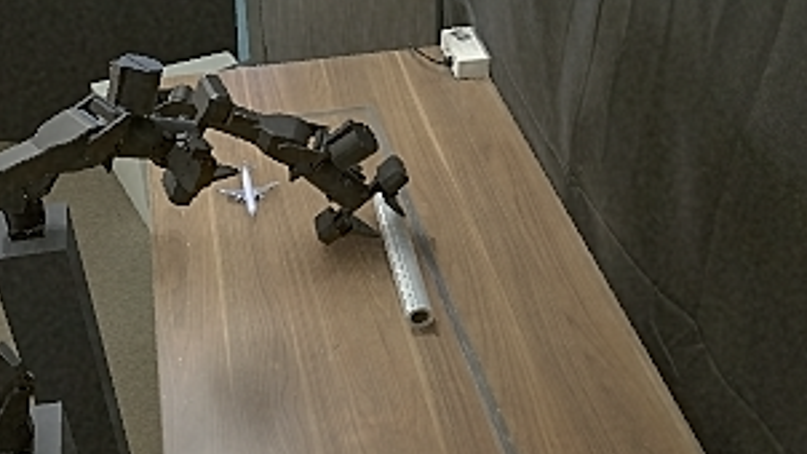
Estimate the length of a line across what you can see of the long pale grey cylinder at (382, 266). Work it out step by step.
Actual size: about 9.2 cm
Opposite edges: (364, 274), (415, 253)
Size in the image = sqrt((415 - 364)^2 + (274 - 253)^2) = 55 px
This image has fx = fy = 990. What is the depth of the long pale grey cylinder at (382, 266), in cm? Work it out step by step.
Depth = focal length * actual size / size in the image = 990 * 9.2 / 55 = 165.6 cm
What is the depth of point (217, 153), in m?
1.954
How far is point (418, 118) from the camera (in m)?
2.005
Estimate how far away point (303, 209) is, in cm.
180.6
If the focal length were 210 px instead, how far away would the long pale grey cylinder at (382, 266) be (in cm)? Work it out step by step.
Depth = focal length * actual size / size in the image = 210 * 9.2 / 55 = 35.1 cm
